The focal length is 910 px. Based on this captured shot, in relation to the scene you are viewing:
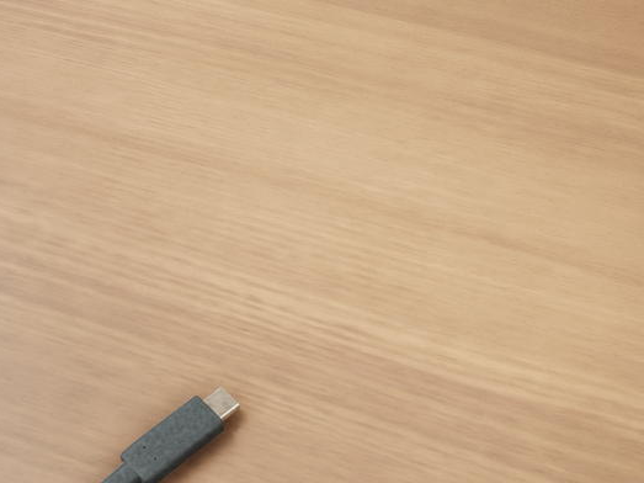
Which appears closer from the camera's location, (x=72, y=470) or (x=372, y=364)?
(x=72, y=470)

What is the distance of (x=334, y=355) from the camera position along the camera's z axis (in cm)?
25.5

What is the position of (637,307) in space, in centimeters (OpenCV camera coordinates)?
(9.3, 1.9, 26.7)

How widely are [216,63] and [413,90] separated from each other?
0.07 meters

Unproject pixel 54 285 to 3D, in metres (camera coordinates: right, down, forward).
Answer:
(-0.078, 0.013, 0.270)

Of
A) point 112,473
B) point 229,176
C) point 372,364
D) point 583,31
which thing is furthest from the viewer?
point 583,31

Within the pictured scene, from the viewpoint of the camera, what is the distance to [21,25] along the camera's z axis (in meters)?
0.35

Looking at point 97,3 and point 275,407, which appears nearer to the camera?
point 275,407

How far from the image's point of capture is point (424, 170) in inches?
11.93

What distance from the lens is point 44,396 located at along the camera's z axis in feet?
0.81

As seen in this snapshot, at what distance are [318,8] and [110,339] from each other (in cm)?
16.9

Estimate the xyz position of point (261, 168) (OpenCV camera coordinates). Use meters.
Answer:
(-0.020, -0.024, 0.303)

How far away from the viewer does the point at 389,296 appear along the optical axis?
0.27 meters

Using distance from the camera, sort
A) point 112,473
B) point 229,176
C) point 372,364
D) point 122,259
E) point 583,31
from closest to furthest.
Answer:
1. point 112,473
2. point 372,364
3. point 122,259
4. point 229,176
5. point 583,31

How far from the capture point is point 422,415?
0.795 feet

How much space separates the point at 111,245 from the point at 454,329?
107mm

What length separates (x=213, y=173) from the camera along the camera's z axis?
301 millimetres

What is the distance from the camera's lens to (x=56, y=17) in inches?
13.97

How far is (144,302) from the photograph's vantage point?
10.48 inches

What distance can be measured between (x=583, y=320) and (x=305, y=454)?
9.1cm

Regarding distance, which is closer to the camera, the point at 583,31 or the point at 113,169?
the point at 113,169

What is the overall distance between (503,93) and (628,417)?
134 millimetres

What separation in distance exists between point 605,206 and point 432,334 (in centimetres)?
7.9
